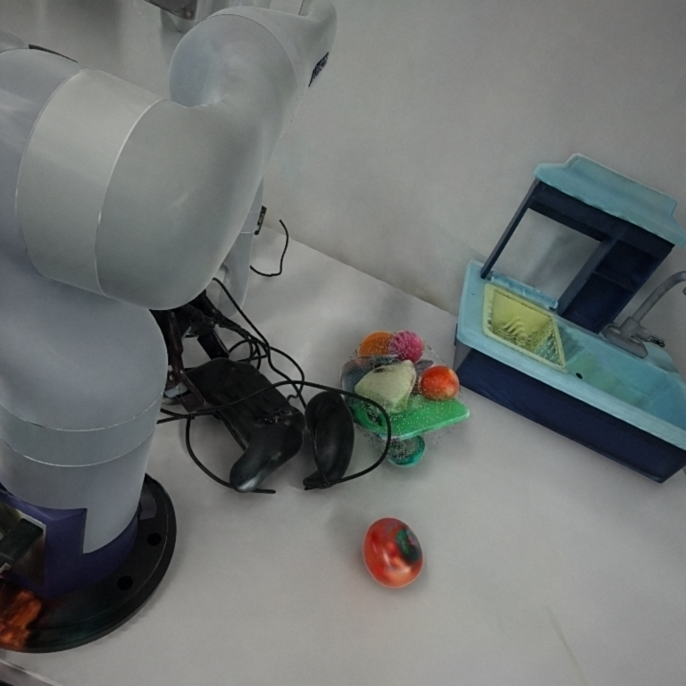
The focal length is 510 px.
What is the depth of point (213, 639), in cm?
38.8
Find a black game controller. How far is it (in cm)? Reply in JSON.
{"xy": [272, 417], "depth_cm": 51.8}
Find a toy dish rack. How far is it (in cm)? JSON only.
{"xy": [517, 326], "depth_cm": 87.7}
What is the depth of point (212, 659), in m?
0.38
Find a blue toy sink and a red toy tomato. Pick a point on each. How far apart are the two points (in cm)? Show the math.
Blue toy sink: at (638, 411), depth ≈ 70.8 cm
Red toy tomato: at (391, 547), depth ≈ 45.7 cm
Offset across the image ≈ 37.8 cm
Depth offset = 70.8 − 45.7 = 25.1 cm
Total distance = √(offset across the image² + depth offset²) = √(37.8² + 25.1²) = 45.4 cm
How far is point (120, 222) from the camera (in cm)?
19.2
